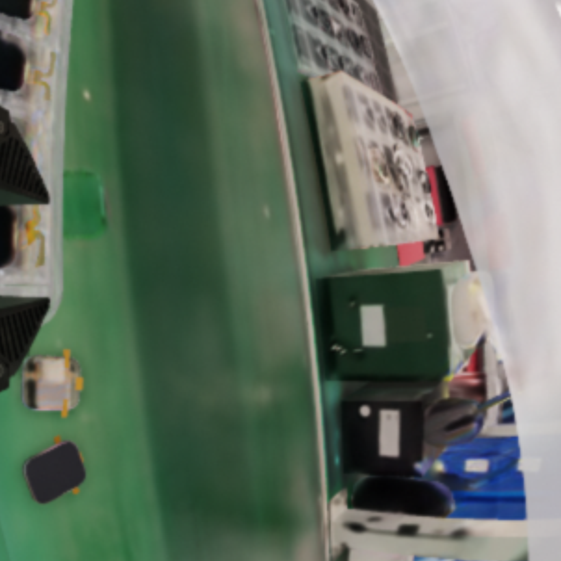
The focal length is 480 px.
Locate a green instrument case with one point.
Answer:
(417,316)

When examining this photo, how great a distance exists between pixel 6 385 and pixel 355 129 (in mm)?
554

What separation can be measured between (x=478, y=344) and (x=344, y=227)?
0.763 feet

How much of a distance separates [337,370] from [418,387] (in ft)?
0.469

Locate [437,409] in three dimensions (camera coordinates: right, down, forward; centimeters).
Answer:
(20.2, 16.8, 58.8)

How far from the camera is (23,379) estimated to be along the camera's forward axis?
272mm

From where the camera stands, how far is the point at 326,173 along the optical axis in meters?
0.641

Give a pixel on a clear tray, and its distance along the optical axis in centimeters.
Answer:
[39, 117], 23.0 centimeters

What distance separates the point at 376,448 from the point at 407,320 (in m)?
0.189

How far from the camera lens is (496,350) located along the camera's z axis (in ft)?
1.843

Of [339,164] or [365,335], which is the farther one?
[339,164]

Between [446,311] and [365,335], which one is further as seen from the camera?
[365,335]

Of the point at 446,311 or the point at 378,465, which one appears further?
the point at 378,465

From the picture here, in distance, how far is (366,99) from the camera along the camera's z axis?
0.669 meters

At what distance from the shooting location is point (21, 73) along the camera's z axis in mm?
220

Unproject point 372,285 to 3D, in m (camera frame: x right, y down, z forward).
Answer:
(0.111, 0.007, 0.578)

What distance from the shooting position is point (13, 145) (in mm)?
149

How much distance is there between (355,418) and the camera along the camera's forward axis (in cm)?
63.6

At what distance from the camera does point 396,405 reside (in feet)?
2.006
